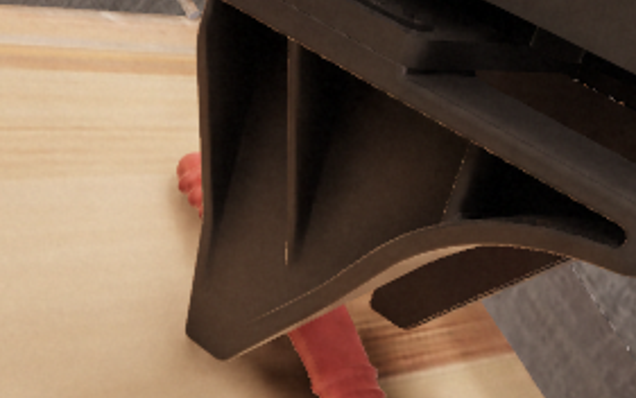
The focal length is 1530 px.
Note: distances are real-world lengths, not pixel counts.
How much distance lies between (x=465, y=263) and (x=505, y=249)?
0.01 metres

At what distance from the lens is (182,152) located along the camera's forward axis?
1.177ft

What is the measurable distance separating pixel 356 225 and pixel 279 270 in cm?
2.3

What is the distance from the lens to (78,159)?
0.33 m

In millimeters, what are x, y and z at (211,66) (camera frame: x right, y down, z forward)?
(-19, -24, 281)

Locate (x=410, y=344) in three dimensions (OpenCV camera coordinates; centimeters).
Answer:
(2.2, 3.5, 36.6)

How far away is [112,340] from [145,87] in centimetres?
8.5

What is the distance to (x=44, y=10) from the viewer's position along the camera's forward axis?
362 millimetres

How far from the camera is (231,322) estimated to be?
303 mm

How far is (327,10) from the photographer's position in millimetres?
254

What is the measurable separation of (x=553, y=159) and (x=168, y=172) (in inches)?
5.57

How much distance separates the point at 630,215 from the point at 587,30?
3.7cm

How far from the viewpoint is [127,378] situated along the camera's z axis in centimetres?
29.8

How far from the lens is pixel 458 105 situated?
0.24 metres

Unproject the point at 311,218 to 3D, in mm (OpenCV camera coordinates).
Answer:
(-1, 4, 284)

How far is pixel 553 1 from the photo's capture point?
0.800 feet

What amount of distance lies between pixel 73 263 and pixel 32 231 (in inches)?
0.40

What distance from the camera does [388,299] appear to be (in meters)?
0.35
